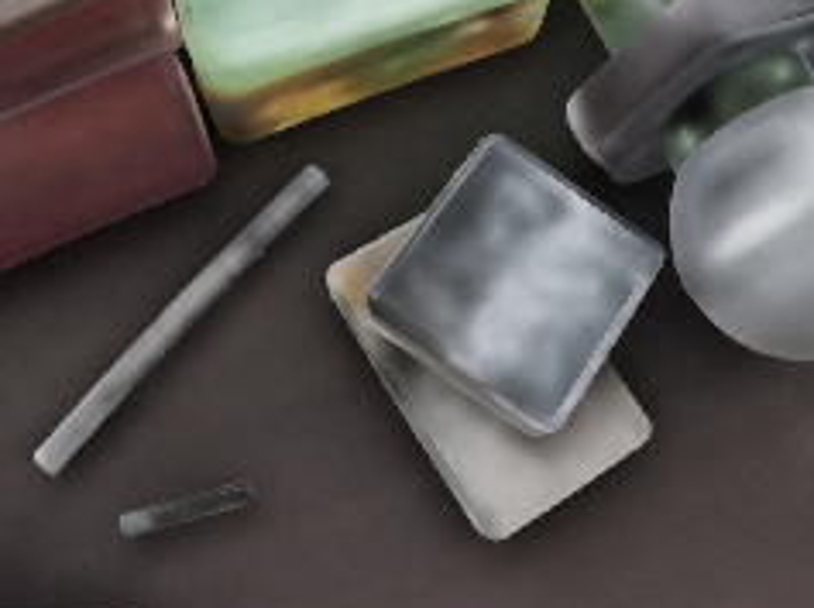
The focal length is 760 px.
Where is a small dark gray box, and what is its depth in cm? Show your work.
Pixel: (499, 235)
Endpoints: (449, 380), (581, 189)
Size in pixels = √((581 - 449)² + (380 - 189)²) = 232 px
Physical size ≈ 4.3 cm
Distance = focal length · physical size / size in pixels = 760 · 4.3 / 232 = 14.1 cm
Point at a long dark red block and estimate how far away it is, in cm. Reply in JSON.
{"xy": [42, 197], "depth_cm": 13.6}
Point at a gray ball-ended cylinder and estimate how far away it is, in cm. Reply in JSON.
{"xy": [685, 36], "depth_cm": 12.8}
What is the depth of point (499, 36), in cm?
17.7
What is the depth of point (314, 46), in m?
0.145
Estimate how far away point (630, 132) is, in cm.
15.0
